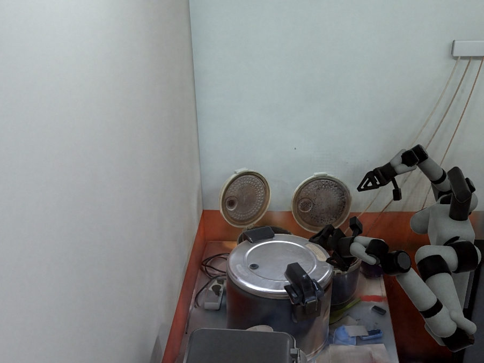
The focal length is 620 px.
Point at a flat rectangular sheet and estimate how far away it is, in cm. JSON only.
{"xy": [339, 360], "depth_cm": 220.1}
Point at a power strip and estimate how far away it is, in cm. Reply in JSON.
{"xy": [218, 287], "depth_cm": 260.0}
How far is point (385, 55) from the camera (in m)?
2.44
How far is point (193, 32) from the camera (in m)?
2.49
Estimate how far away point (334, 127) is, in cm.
261.5
